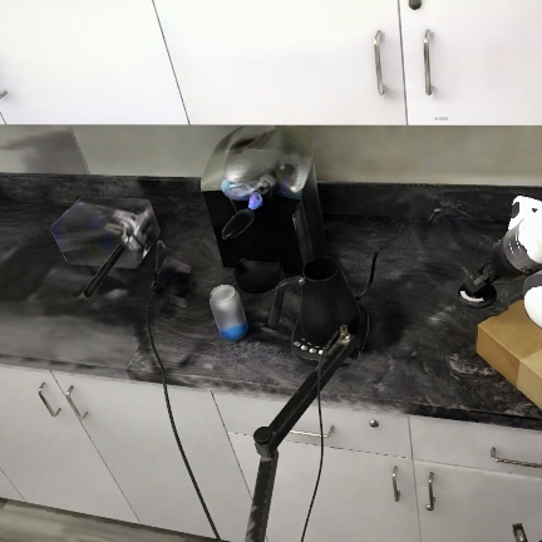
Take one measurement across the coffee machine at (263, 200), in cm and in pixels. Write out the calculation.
Physical size ~ 27.1 cm
Edge pixels: (207, 208), (318, 193)
Size in pixels = sqrt((318 - 207)**2 + (208 - 193)**2) = 112 px
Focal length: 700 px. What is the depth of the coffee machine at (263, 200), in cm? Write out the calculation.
Depth = focal length * physical size / size in pixels = 700 * 27.1 / 112 = 169.4 cm
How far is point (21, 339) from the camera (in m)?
1.712
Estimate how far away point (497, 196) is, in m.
1.733
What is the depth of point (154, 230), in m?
1.923
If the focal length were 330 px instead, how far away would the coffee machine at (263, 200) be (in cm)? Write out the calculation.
Depth = focal length * physical size / size in pixels = 330 * 27.1 / 112 = 79.8 cm
